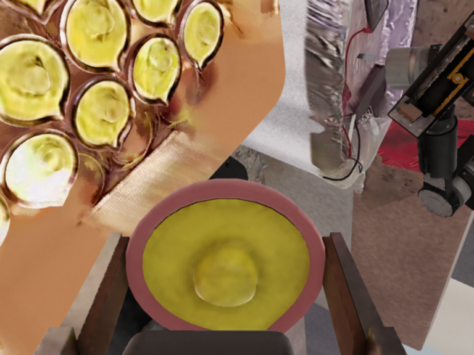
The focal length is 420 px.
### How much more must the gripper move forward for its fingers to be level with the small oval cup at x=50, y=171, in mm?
197mm

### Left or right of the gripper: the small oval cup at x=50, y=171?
left

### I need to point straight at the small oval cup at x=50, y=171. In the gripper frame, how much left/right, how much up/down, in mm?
left by 155mm; down by 67mm

